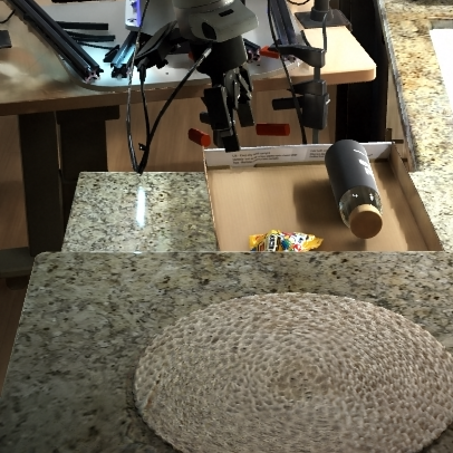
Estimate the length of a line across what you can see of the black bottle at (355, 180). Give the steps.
Real size ~ 6.8 cm
Edge pixels: (332, 188), (373, 175)
Size in the image = sqrt((373 - 332)**2 + (188 - 175)**2) = 43 px
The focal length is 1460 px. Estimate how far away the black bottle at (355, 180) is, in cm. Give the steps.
Distance from the camera = focal length * real size / size in the image = 1460 * 6.8 / 43 = 230.9 cm
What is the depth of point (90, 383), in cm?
168.4
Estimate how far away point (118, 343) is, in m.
1.759
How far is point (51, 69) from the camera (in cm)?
252.5
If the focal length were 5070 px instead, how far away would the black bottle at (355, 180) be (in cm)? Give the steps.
Distance from the camera = focal length * real size / size in the image = 5070 * 6.8 / 43 = 801.8 cm
